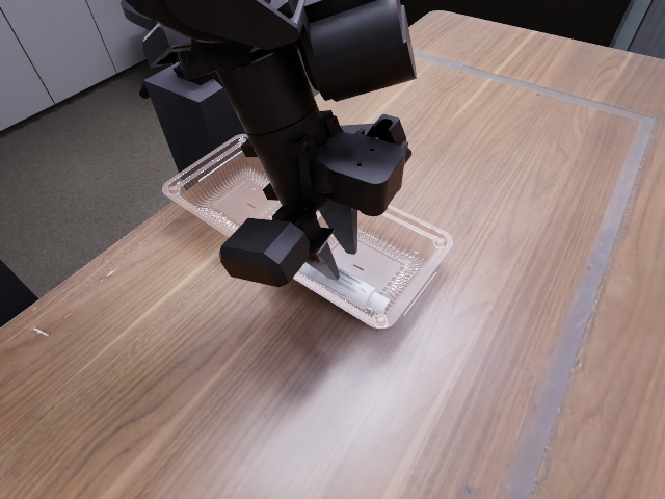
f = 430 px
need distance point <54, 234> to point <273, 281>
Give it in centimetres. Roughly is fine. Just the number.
179
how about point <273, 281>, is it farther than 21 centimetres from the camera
Yes
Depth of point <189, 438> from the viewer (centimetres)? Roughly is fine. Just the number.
35
